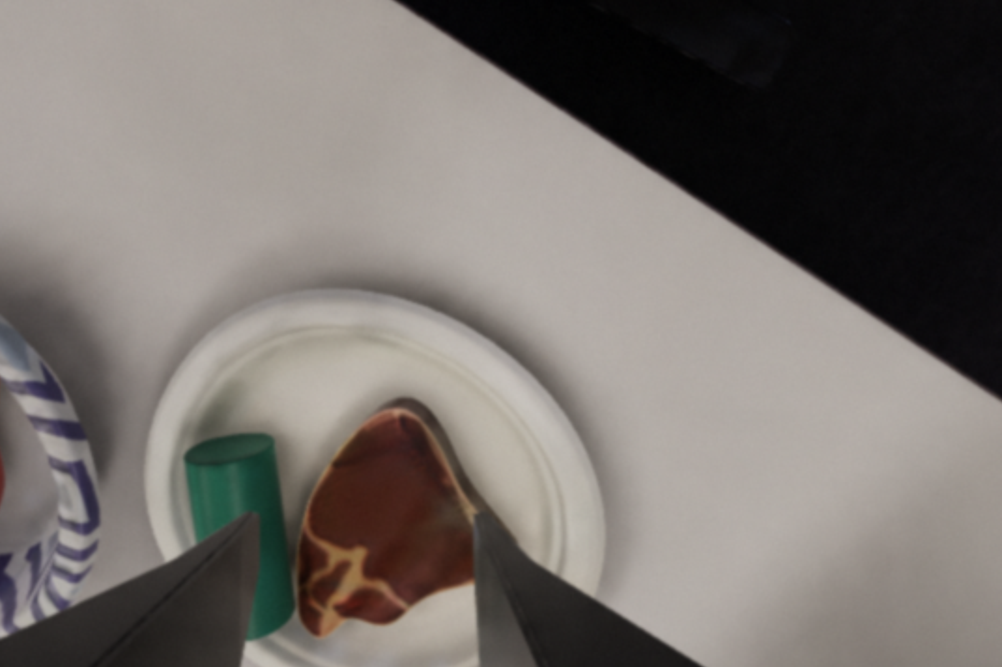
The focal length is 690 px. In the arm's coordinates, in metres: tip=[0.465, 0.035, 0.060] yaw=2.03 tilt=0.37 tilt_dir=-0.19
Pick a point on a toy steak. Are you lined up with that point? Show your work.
Toy steak: pixel (417, 497)
Where the gripper would land: (450, 381)
Offset right in the image ~ -0.009 m
Offset up in the image ~ -0.037 m
Image right, in the arm's axes = (cos(yaw), sin(yaw)) = (cos(2.03), sin(2.03)) = (-0.443, 0.896)
Image up, in the arm's axes = (-sin(yaw), cos(yaw)) = (-0.896, -0.443)
Move = offset right * image right + offset up * image up = -0.009 * (-0.443, 0.896) + (-0.037) * (-0.896, -0.443) = (0.037, 0.008) m
Target = tip + move = (0.465, 0.035) + (0.037, 0.008) = (0.502, 0.043) m
Length of the move = sqrt(0.037**2 + 0.008**2) = 0.038 m
Lined up (within 0.02 m)? 0.038 >= 0.02, so no
